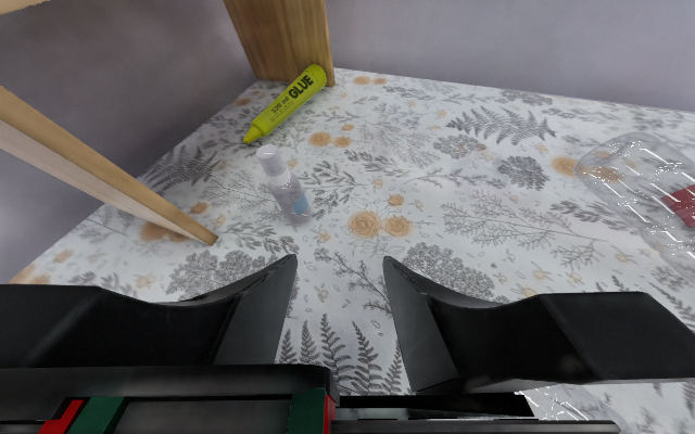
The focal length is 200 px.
Query: Is the clear unlabelled bottle near (632, 181) positioned to the left or right of the gripper in this frame?
A. right B. left
Result: A.
Query: With respect to the gripper, is the wooden shelf near (67, 158) located on the left or on the right?
A. left B. right
Result: A.
Query: Sideways adjustment for the small clear spray bottle near (292, 191)?
A. 0.052 m left B. 0.052 m right
Result: A.
Query: hand lined up w/ pixel (338, 247) to within 0.04 m?
A. No B. Yes
Result: A.
